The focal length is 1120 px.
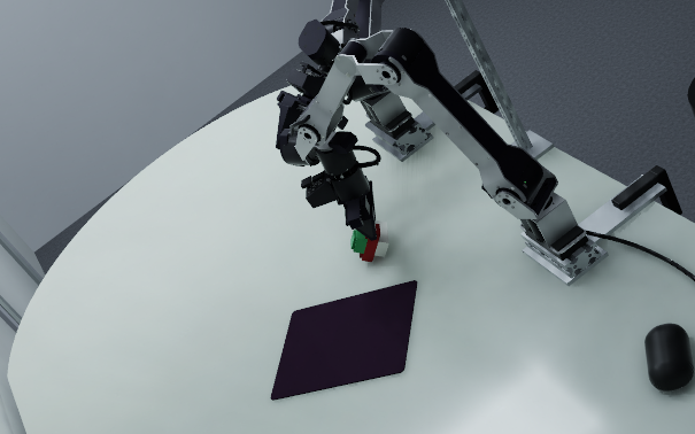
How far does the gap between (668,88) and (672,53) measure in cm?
17.5

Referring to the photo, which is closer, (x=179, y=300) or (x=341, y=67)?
(x=341, y=67)

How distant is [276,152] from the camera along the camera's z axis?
2.473 metres

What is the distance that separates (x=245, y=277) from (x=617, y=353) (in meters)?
0.841

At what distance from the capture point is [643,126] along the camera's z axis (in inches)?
124.55

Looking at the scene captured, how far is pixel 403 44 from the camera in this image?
159.8cm

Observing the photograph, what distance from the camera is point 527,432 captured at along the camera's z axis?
151.9cm

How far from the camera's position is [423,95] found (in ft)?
5.330

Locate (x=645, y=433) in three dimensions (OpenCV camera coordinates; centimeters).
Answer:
(38.5, 27.9, 142.2)

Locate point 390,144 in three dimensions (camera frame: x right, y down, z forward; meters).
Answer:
(0.084, -0.143, 2.229)

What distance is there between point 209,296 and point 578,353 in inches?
32.91

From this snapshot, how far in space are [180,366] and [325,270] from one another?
1.049 ft

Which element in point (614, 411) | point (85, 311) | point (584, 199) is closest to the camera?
point (614, 411)

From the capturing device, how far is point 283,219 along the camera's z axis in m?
2.248

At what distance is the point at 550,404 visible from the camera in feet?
5.041

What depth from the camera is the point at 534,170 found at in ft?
5.501
